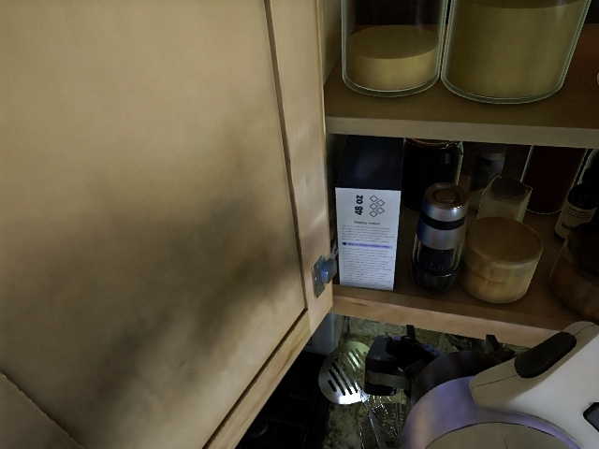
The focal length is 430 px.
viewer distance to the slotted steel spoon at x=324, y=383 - 755 millimetres
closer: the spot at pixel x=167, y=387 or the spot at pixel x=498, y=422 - The spot at pixel x=498, y=422
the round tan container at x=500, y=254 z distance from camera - 502 millimetres
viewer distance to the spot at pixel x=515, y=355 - 351 millimetres
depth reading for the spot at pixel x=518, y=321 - 510 millimetres
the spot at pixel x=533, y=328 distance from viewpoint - 505 millimetres
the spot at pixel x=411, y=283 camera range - 572 millimetres
